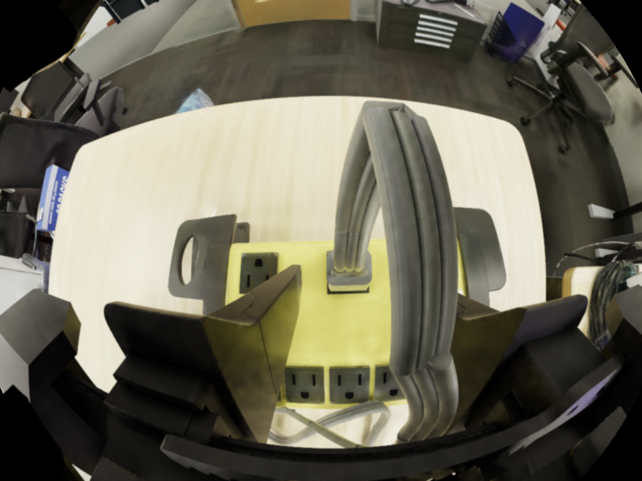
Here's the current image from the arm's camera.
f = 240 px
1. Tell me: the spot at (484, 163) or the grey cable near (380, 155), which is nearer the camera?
the grey cable near (380, 155)
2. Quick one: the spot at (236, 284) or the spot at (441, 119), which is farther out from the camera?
the spot at (441, 119)
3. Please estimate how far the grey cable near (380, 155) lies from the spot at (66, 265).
around 43.7 centimeters
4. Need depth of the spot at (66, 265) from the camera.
around 21.9 centimeters
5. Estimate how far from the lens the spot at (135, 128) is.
around 24.6 centimeters
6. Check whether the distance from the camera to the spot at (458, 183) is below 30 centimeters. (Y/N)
Y
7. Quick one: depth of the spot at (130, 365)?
around 3.7 centimeters
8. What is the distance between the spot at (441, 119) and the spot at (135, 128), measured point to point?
around 38.8 centimeters
